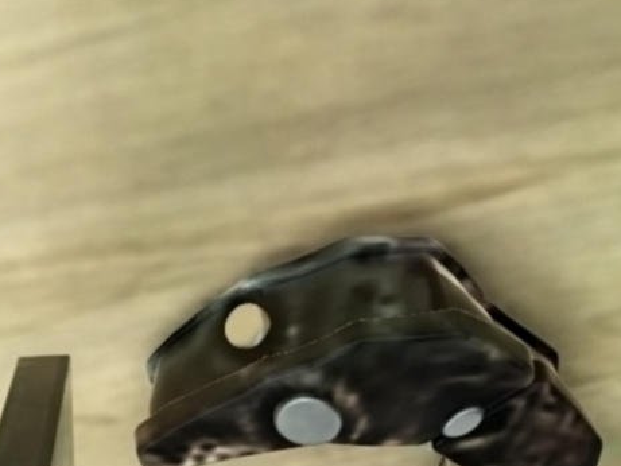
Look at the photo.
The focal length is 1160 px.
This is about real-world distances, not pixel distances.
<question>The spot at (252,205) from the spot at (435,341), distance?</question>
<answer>Roughly 3.4 centimetres.</answer>
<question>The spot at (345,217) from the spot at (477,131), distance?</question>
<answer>Roughly 2.3 centimetres.</answer>
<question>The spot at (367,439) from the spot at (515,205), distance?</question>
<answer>Roughly 4.1 centimetres.</answer>
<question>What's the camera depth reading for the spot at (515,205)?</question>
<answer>Roughly 17.6 centimetres.</answer>
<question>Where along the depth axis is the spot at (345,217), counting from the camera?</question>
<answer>Roughly 17.4 centimetres.</answer>
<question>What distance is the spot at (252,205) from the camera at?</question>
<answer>Roughly 17.2 centimetres.</answer>
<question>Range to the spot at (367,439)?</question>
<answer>Roughly 16.7 centimetres.</answer>
